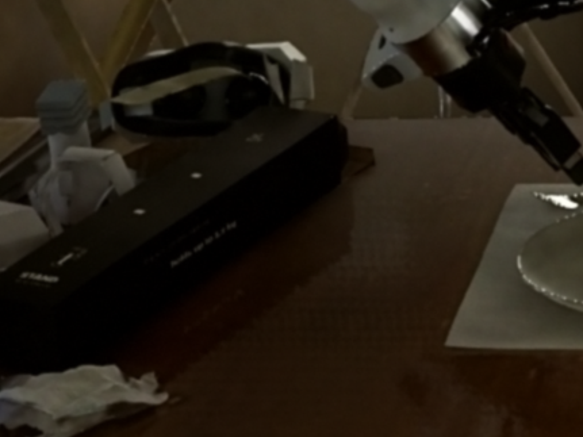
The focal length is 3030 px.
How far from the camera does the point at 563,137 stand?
2645 mm

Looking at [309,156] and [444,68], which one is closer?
[444,68]

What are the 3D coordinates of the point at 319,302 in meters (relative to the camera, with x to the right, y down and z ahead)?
(0.024, 0.072, 2.591)

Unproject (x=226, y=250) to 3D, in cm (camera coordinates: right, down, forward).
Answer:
(-5.7, 2.9, 268.3)

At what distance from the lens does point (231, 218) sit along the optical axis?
268.2 centimetres

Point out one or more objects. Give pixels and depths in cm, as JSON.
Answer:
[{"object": "white plate", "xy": [567, 276], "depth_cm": 256.7}, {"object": "black long box", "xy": [277, 152], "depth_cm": 273.6}]

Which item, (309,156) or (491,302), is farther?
(309,156)

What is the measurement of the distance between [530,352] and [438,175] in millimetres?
407

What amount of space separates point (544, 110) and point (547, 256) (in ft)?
0.443

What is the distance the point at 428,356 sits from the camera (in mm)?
2471

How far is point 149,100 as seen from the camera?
2.809 meters

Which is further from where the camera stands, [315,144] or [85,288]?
[315,144]

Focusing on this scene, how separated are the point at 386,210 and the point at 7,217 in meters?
0.373

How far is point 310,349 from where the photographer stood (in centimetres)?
250.4

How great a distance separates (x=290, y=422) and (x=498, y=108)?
44.3 cm

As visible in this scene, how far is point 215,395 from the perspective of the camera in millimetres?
2440

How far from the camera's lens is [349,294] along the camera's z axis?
8.532 ft

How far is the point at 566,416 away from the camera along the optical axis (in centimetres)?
234.8
